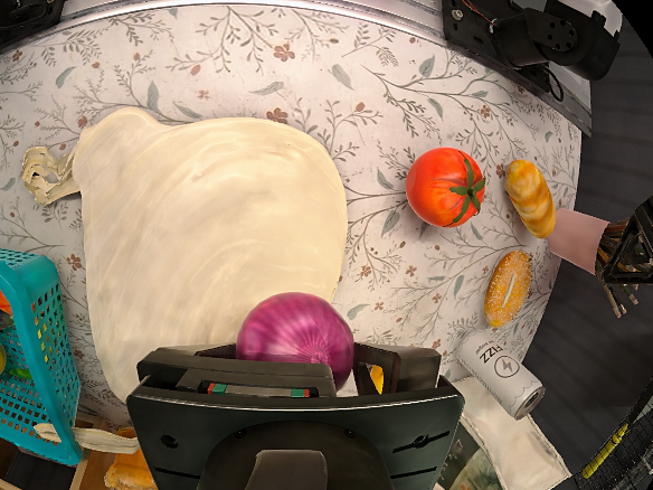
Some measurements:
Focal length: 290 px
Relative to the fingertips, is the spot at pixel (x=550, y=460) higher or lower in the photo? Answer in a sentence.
The spot at pixel (x=550, y=460) is lower in the photo.

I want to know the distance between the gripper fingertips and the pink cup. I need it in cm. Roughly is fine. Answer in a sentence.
The gap from the gripper tips to the pink cup is around 44 centimeters.

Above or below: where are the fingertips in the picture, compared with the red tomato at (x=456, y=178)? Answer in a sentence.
In the picture, the fingertips are below the red tomato at (x=456, y=178).

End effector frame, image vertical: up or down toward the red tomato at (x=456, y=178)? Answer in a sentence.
In the camera picture, the jaws need to travel toward the red tomato at (x=456, y=178) by going up.

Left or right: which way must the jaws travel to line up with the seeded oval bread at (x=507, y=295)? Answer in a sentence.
For alignment with the seeded oval bread at (x=507, y=295), the direction of travel is right.

